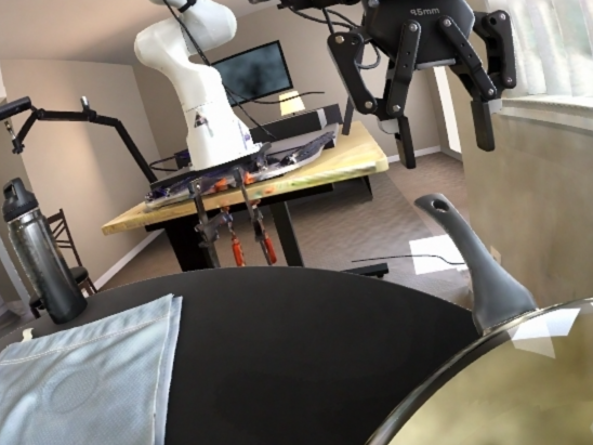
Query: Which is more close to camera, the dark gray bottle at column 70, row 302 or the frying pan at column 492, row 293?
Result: The frying pan
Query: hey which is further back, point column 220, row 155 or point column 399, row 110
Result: Point column 220, row 155
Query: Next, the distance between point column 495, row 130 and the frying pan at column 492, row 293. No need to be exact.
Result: Approx. 82 cm
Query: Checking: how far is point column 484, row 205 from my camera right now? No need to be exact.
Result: Approx. 102 cm
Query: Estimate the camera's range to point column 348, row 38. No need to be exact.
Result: Approx. 18 cm
